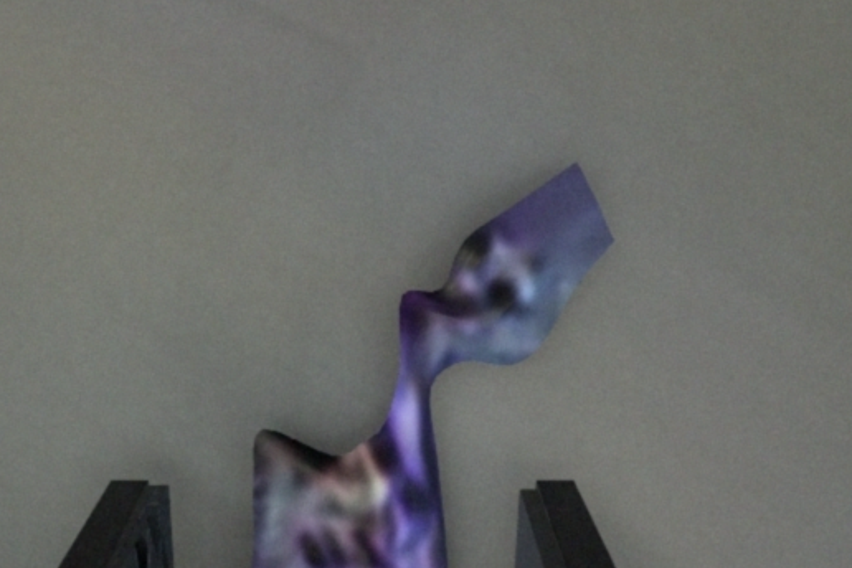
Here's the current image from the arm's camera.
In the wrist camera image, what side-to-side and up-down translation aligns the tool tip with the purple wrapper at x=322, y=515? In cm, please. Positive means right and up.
[-0.4, +0.1]
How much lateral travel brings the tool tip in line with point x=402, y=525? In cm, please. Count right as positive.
+1.1
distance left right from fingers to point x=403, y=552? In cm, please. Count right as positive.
+1.1
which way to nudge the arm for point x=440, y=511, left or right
right
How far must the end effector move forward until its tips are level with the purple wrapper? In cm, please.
1.0
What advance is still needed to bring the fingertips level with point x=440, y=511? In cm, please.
1.8
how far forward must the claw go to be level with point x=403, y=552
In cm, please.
1.1
